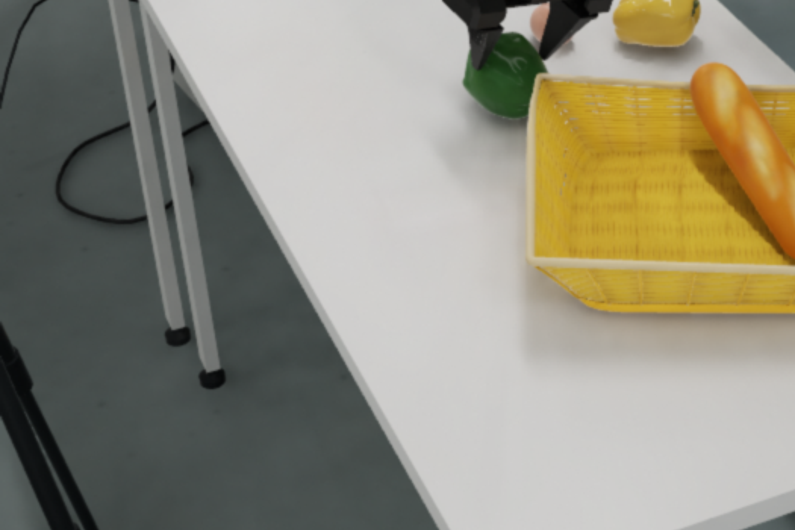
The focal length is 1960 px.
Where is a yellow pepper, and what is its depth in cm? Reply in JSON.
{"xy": [638, 12], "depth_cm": 215.4}
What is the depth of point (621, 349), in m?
1.757
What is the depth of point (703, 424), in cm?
167.0
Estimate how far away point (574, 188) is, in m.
1.948
